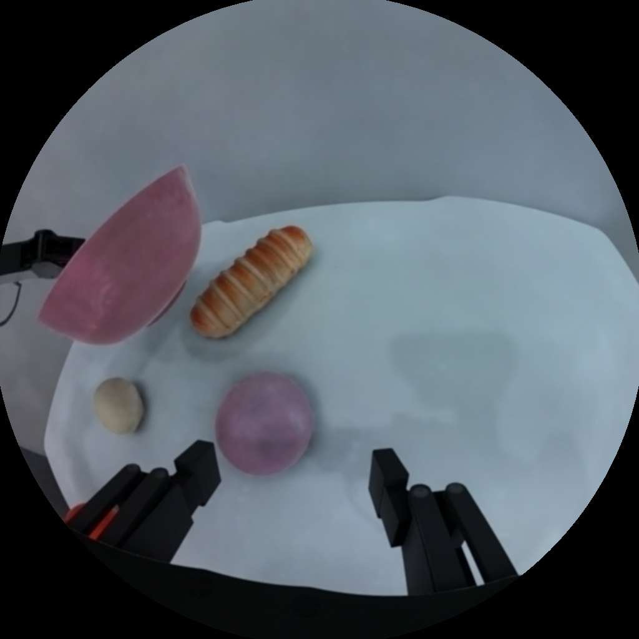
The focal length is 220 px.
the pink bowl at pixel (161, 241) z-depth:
8.7 centimeters
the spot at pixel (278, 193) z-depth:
31.6 centimeters
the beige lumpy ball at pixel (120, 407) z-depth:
14.2 centimeters
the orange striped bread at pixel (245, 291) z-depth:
18.2 centimeters
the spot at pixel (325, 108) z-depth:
19.3 centimeters
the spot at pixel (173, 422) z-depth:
16.3 centimeters
